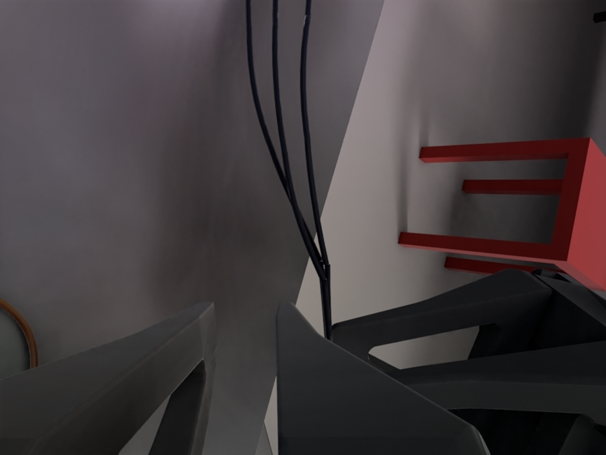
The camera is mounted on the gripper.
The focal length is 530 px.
The camera is separated from the stool at (x=584, y=211) by 120 centimeters.
A string stretched from the black wire at (x=324, y=284) to the stool at (x=584, y=211) would measure 122 centimeters.
Relative to the camera, the black wire at (x=324, y=284) sits at a depth of 16 centimeters.
The spot at (x=4, y=250) lies at roughly 14 centimeters from the camera.
Seen from the camera, the spot at (x=434, y=333) lies at a depth of 18 centimeters.
